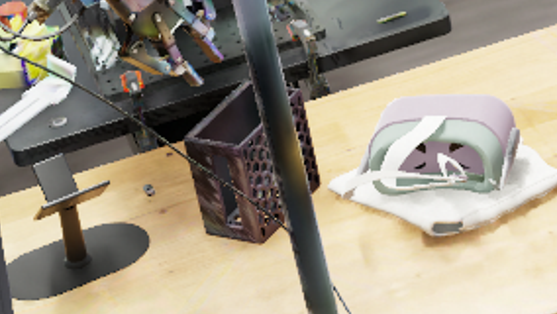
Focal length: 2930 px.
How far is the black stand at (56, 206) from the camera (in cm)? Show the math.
True size: about 15.1 cm
Opposite edges: (39, 163), (87, 284)
Size in pixels = sqrt((87 - 39)^2 + (284 - 163)^2) = 130 px
Distance = focal length * true size / size in pixels = 2930 * 15.1 / 130 = 340.3 cm
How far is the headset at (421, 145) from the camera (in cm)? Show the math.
True size: about 17.6 cm
Opposite edges: (367, 148), (519, 141)
Size in pixels = sqrt((519 - 367)^2 + (148 - 141)^2) = 152 px
Distance = focal length * true size / size in pixels = 2930 * 17.6 / 152 = 339.3 cm
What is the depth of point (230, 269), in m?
3.345
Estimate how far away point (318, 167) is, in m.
3.506
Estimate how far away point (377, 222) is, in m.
3.380
